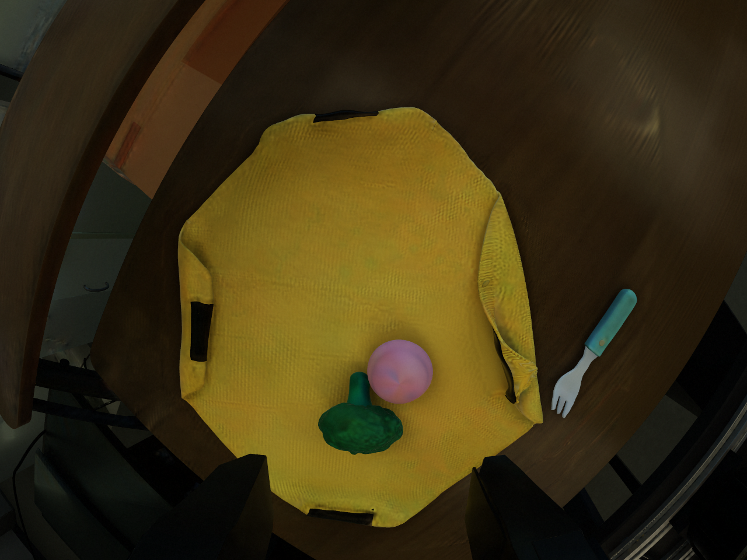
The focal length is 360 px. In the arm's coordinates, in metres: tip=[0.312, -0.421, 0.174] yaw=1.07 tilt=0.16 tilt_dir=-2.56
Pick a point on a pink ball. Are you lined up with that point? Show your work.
Pink ball: at (387, 373)
Spot straight below the gripper: (400, 355)
Error right in the image ≈ -0.008 m
Error up in the image ≈ -0.010 m
Image right, in the arm's axes = (cos(yaw), sin(yaw)) = (cos(1.07), sin(1.07)) = (0.480, 0.877)
Image up, in the arm's axes = (-sin(yaw), cos(yaw)) = (-0.877, 0.480)
Move = error right × image right + error up × image up = -0.008 × (0.480, 0.877) + (-0.010) × (-0.877, 0.480) = (0.005, -0.012) m
New position = tip + move = (0.312, -0.421) + (0.005, -0.012) = (0.317, -0.433) m
Distance to move = √(0.005² + (-0.012)²) = 0.013 m
Lined up (within 0.02 m)? 0.013 < 0.02, so yes
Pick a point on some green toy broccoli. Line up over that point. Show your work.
Green toy broccoli: at (342, 427)
Spot straight below the gripper: (400, 355)
Error right in the image ≈ -0.034 m
Error up in the image ≈ -0.044 m
Image right, in the arm's axes = (cos(yaw), sin(yaw)) = (cos(1.07), sin(1.07)) = (0.480, 0.877)
Image up, in the arm's axes = (-sin(yaw), cos(yaw)) = (-0.877, 0.480)
Move = error right × image right + error up × image up = -0.034 × (0.480, 0.877) + (-0.044) × (-0.877, 0.480) = (0.022, -0.051) m
New position = tip + move = (0.312, -0.421) + (0.022, -0.051) = (0.334, -0.472) m
Distance to move = √(0.022² + (-0.051)²) = 0.056 m
Lined up to begin with (within 0.02 m)? 0.056 ≥ 0.02, so no
